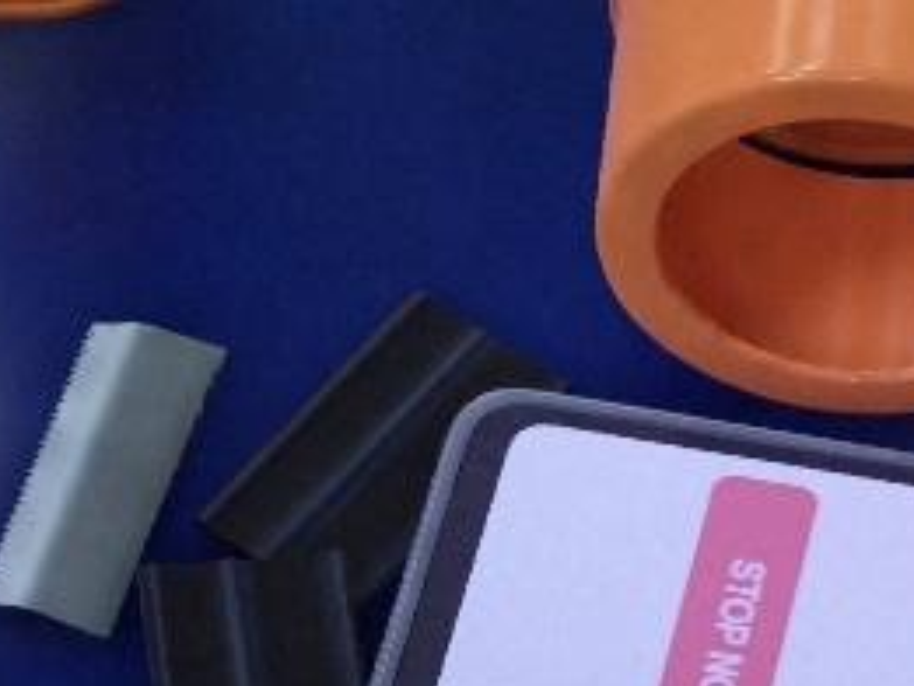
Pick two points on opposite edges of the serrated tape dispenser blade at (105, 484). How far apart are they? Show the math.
Real span ≈ 2.0 cm
Edge pixels: (39, 457), (160, 506)
Span in the image = √((160 − 39)² + (506 − 457)²) = 131 px
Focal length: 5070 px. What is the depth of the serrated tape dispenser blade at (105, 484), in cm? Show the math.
Distance from the camera = focal length × real span / span in the image = 5070 × 2.0 / 131 = 77.4 cm
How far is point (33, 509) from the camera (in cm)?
74.1
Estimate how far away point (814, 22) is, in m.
0.703
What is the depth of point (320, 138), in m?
0.792
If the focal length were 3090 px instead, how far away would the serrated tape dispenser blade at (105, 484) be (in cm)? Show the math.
Distance from the camera = focal length × real span / span in the image = 3090 × 2.0 / 131 = 47.2 cm
